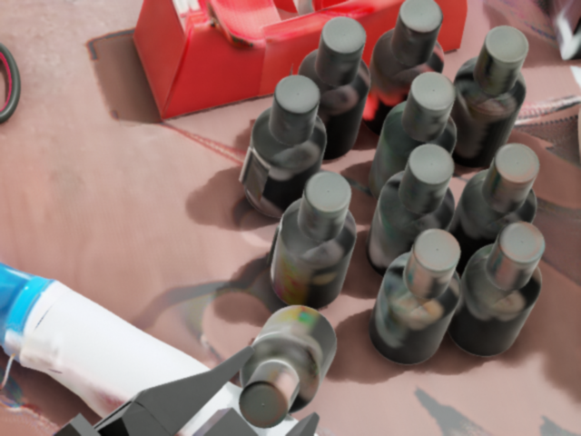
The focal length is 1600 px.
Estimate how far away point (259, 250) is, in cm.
77.7
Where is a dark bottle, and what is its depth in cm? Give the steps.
Pixel: (399, 313)
Opposite edges: (381, 283), (455, 308)
Apparent size = √((455 − 381)² + (308 − 283)²) = 78 px
True size ≈ 3.5 cm
Depth = focal length × true size / apparent size = 1600 × 3.5 / 78 = 71.8 cm
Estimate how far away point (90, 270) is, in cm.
76.2
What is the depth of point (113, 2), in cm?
83.7
